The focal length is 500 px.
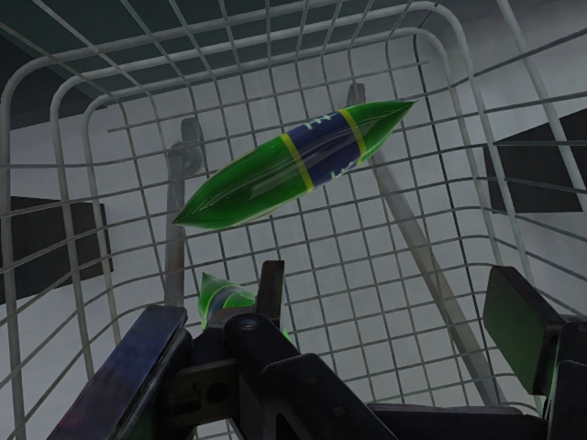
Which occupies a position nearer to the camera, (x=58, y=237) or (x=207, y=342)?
(x=207, y=342)

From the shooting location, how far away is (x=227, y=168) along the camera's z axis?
13.40 inches

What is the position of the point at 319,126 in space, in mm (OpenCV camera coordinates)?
(17, -62, 333)

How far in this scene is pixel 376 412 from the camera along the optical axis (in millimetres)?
93

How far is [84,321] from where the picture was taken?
370 millimetres

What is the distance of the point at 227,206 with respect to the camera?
12.84 inches

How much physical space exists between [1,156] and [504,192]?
1.107 feet

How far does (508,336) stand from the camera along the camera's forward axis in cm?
14.5

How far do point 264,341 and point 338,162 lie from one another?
236mm

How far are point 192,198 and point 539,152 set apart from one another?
49.1 cm

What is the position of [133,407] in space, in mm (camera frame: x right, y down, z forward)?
(-28, 33, 87)

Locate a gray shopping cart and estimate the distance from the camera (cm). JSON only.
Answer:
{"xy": [193, 158], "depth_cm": 72.2}

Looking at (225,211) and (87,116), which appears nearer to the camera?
(225,211)

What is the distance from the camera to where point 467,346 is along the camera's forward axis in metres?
0.53

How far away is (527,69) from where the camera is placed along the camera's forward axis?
0.30 meters

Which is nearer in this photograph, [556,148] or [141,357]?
[141,357]

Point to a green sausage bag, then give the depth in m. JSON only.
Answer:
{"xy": [249, 185], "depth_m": 0.325}

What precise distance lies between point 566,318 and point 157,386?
105mm

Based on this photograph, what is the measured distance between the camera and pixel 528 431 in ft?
0.29
